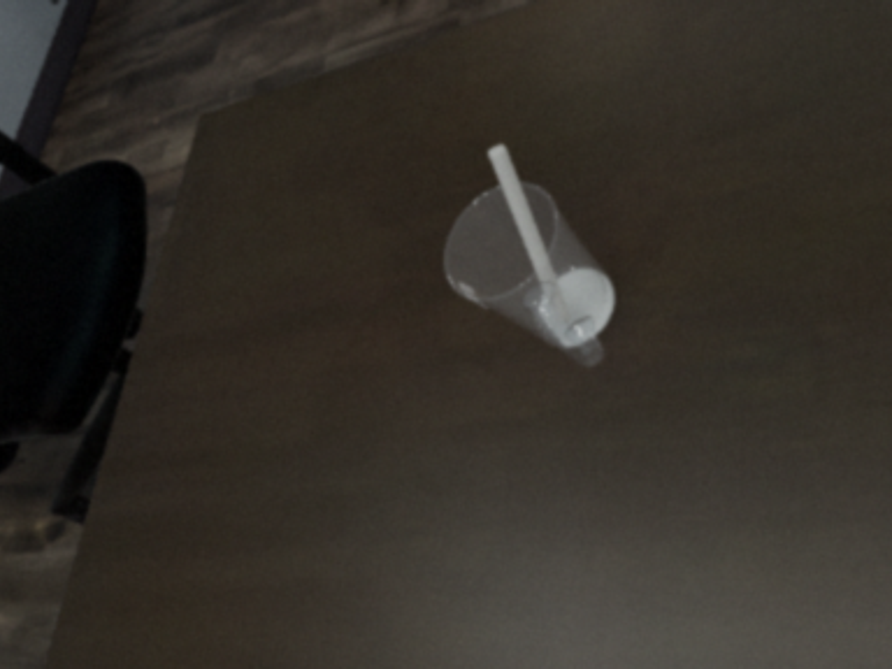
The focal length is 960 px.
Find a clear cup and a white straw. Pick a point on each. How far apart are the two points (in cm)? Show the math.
Clear cup: pixel (570, 289), depth ≈ 60.8 cm
White straw: pixel (514, 196), depth ≈ 60.1 cm
Offset across the image ≈ 6.8 cm
Depth offset = 60.8 - 60.1 = 0.7 cm
Straight-line distance = √(offset across the image² + depth offset²) = √(6.8² + 0.7²) = 6.8 cm
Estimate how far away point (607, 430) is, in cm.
62.6
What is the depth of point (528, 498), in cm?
63.4
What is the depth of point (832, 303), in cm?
58.8
